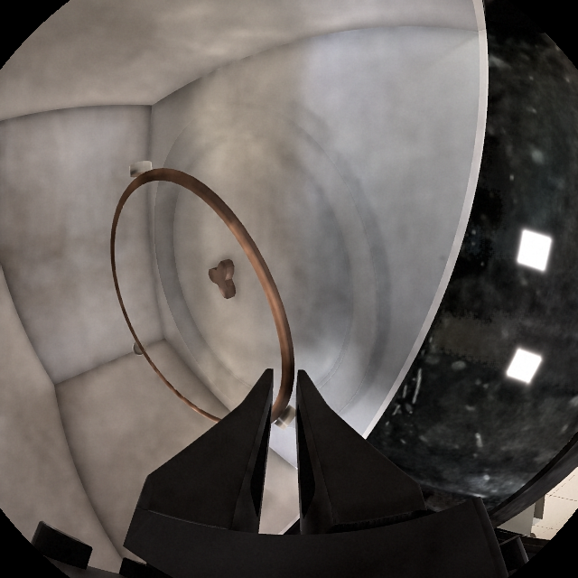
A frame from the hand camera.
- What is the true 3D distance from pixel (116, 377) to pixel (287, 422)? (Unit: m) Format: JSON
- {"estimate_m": 0.26}
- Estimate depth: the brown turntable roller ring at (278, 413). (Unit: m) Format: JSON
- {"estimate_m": 0.12}
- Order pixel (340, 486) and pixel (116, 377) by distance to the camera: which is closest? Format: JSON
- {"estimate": "pixel (340, 486)"}
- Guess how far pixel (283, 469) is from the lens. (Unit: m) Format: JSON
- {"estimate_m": 0.19}
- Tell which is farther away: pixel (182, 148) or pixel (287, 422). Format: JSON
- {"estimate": "pixel (182, 148)"}
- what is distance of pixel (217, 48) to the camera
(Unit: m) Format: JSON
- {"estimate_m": 0.09}
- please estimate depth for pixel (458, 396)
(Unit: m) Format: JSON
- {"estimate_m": 0.14}
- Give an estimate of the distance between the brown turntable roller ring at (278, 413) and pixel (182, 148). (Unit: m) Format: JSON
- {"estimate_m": 0.21}
